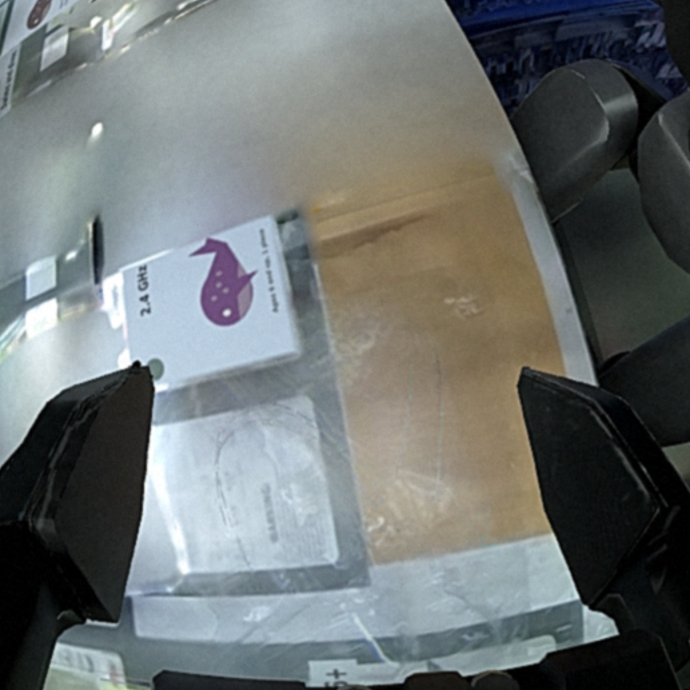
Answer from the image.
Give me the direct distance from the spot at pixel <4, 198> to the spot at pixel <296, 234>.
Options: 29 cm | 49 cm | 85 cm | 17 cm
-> 29 cm
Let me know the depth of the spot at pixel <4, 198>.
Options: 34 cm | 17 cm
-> 34 cm
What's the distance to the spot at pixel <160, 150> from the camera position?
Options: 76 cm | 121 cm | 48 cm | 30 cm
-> 30 cm
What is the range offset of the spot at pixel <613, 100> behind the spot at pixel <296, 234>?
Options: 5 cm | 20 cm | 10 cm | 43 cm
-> 5 cm
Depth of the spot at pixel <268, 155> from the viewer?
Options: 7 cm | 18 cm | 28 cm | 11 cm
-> 28 cm
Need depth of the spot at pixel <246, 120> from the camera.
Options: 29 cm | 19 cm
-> 29 cm
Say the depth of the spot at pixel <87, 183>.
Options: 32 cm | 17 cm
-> 32 cm
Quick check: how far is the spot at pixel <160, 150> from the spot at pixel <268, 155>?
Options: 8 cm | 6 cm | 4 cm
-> 8 cm
